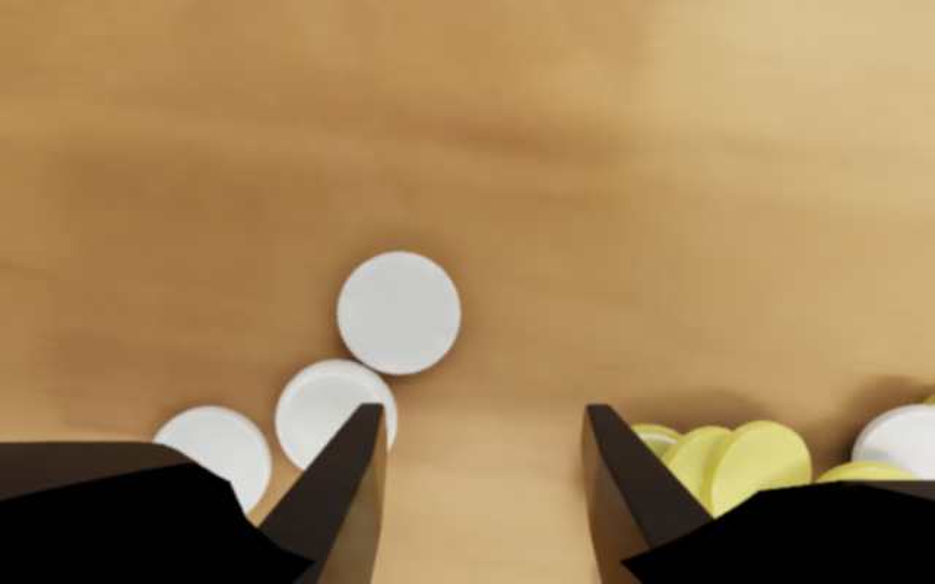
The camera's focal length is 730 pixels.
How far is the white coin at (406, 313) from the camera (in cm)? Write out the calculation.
Actual size ≈ 2.8 cm
Opposite edges: (337, 313), (460, 313)
Apparent size = 460 − 337 = 123 px
Depth = focal length × actual size ÷ apparent size = 730 × 2.8 ÷ 123 = 16.6 cm
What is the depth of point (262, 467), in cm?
17.2
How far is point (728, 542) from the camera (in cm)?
1.6
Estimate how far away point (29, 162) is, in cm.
16.7
